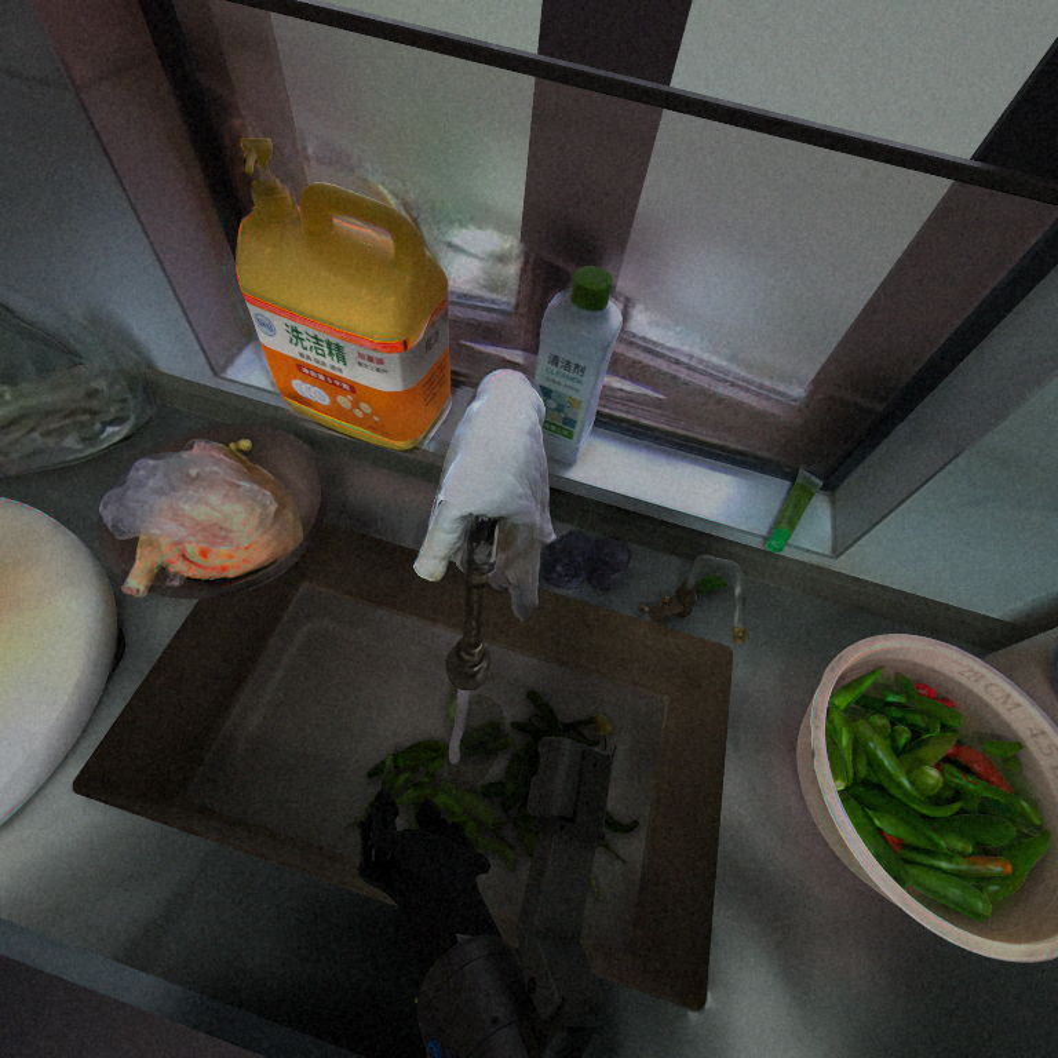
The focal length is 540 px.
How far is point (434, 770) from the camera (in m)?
0.73
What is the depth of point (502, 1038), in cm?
24.0
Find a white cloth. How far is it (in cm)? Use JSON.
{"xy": [488, 448], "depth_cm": 33.9}
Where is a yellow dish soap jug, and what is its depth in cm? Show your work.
Pixel: (336, 364)
Endpoints: (245, 299), (447, 292)
Size in the image = √((447 − 245)² + (299 − 292)²) = 202 px
True size ≈ 20.6 cm
Depth = focal length × true size ÷ size in the image = 540 × 20.6 ÷ 202 = 55.1 cm
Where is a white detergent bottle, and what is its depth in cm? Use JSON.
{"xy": [572, 353], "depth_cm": 57.3}
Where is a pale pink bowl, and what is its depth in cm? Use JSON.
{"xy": [962, 730], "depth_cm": 57.1}
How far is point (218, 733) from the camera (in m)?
0.74
